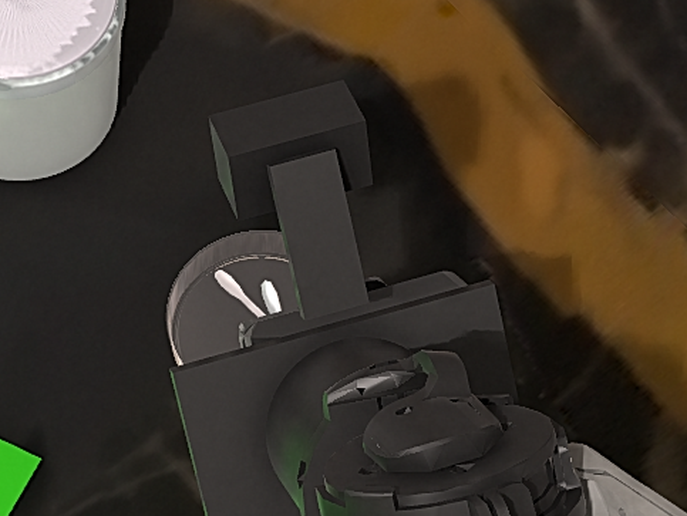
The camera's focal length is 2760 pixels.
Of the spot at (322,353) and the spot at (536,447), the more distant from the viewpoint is the spot at (322,353).
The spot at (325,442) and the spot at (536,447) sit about 85 mm from each other.
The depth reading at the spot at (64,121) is 995 mm.
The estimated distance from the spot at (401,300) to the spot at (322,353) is 38 mm.
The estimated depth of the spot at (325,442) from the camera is 770 mm.
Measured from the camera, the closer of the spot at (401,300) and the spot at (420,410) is the spot at (420,410).
